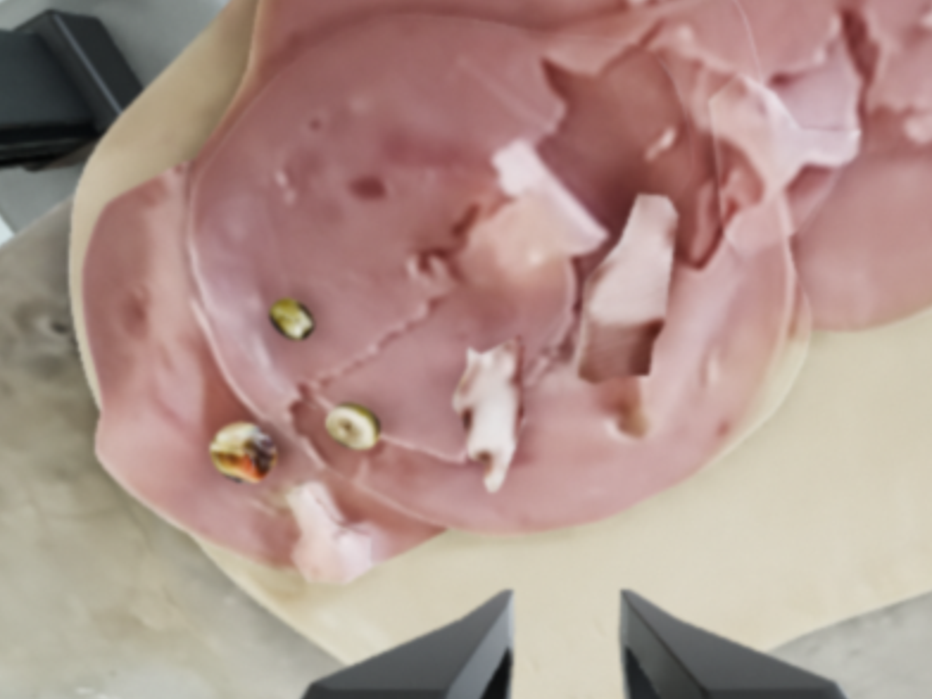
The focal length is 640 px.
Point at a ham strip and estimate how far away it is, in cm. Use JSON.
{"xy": [631, 324], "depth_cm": 16.4}
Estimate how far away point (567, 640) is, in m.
0.23
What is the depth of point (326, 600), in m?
0.22
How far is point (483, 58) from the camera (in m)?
0.14
